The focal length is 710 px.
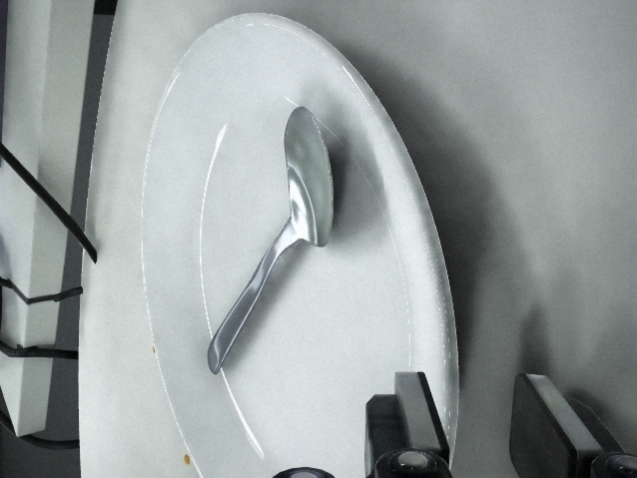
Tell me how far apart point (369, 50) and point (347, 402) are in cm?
10.8

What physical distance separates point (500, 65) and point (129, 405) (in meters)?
0.328

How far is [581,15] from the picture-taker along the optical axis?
5.79 inches

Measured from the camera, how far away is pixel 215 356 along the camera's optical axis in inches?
11.33

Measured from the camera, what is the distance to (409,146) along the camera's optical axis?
19.4 centimetres

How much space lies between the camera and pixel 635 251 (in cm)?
14.4

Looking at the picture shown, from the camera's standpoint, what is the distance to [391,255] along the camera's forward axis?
0.651ft

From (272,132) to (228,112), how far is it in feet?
0.087

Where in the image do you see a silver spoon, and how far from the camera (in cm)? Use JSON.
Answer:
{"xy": [314, 181], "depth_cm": 21.7}

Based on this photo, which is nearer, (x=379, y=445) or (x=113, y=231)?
(x=379, y=445)

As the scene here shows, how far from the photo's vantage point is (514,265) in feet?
0.557

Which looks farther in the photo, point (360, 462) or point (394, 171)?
point (360, 462)

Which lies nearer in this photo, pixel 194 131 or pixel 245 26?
pixel 245 26

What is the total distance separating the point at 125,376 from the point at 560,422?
329 mm

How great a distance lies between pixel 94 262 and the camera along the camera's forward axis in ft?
1.440

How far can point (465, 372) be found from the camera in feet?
0.615

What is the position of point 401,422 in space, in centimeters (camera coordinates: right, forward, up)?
(1.7, 14.4, -3.7)

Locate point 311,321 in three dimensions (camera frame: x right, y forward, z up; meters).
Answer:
(-0.002, 0.237, -0.028)
